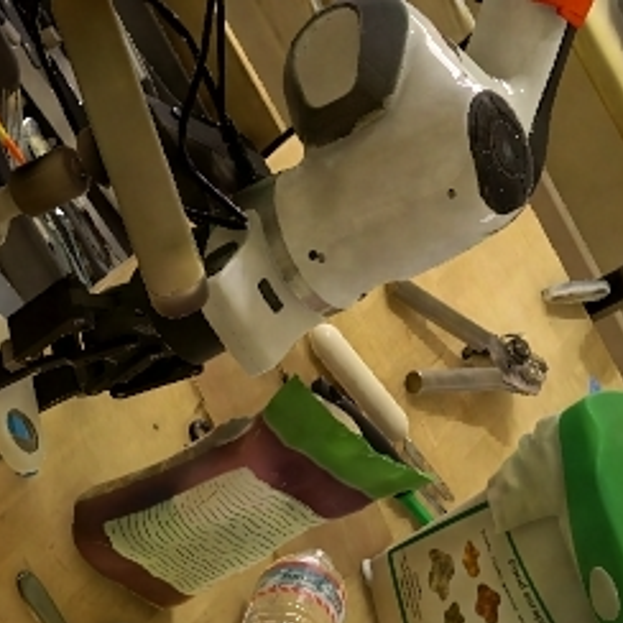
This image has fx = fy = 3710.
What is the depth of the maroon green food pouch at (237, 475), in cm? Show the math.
Real size ≈ 8.7 cm
Endpoints: (214, 428), (274, 551)
Apparent size = √((274 − 214)² + (551 − 428)²) = 137 px
Distance = focal length × real size ÷ apparent size = 3710 × 8.7 ÷ 137 = 235.6 cm
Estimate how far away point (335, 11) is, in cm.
212.1
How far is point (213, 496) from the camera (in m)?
2.262
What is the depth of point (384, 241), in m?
2.062
